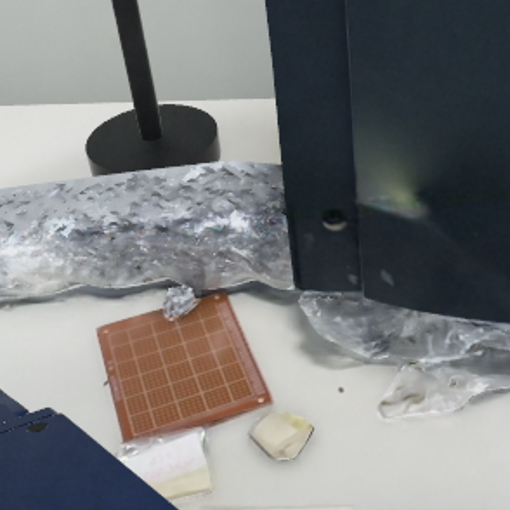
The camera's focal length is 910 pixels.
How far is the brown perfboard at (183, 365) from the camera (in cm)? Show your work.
True span ≈ 7.2 cm
Opposite edges: (109, 387), (249, 347)
Span in pixels = sqrt((249 - 109)^2 + (387 - 347)^2) = 146 px
Depth = focal length * true span / span in pixels = 910 * 7.2 / 146 = 44.9 cm
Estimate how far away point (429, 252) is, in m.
0.408
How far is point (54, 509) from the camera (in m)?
0.205
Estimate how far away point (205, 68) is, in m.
0.722
